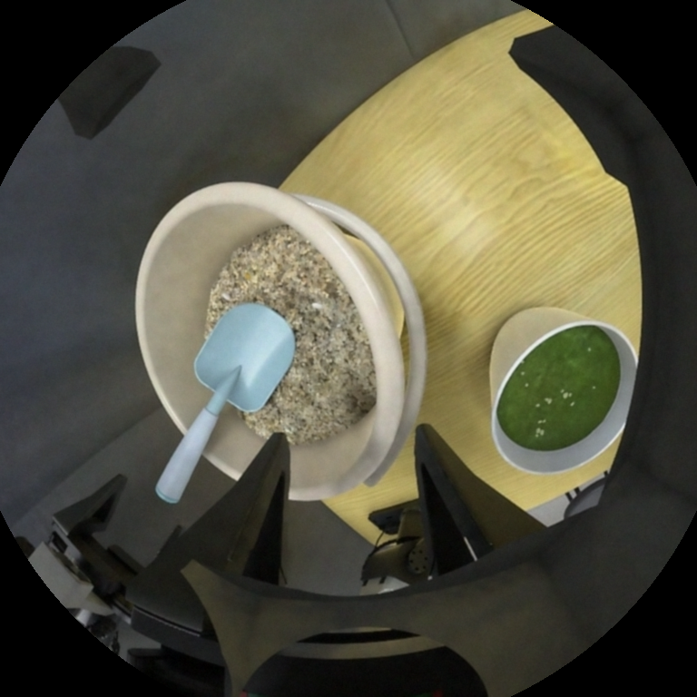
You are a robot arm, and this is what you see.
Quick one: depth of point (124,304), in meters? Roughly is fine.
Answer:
Around 0.26 meters.
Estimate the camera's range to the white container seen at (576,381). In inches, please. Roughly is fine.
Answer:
The white container seen at (576,381) sits about 6 inches away.
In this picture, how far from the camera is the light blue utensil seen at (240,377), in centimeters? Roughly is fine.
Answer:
It's about 22 centimeters away.
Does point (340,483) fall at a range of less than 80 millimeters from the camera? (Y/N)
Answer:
N
